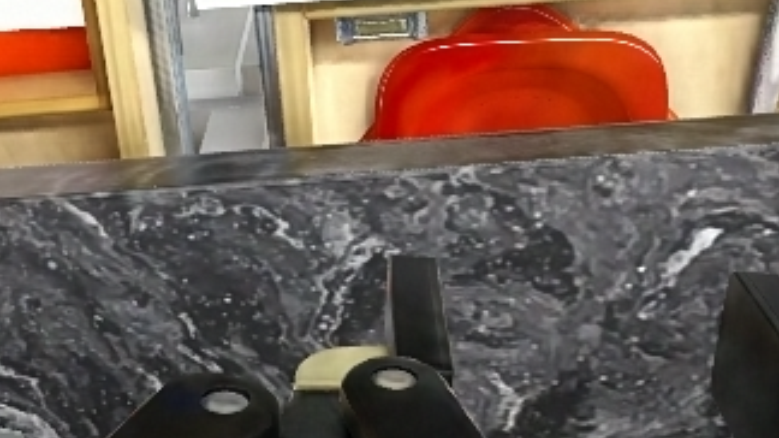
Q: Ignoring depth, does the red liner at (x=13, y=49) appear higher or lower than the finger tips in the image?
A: higher
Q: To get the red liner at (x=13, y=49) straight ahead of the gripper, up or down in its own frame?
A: down
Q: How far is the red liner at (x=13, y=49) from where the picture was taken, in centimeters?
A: 55.1cm
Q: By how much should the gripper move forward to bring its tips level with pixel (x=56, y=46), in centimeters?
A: 38.8cm
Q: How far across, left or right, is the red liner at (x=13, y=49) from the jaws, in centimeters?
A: left: 21.2cm
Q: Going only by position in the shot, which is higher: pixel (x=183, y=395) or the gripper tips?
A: the gripper tips
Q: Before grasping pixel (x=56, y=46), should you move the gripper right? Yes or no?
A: no
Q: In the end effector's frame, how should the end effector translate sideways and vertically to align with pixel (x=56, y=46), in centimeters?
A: left: 19.1cm / down: 4.1cm
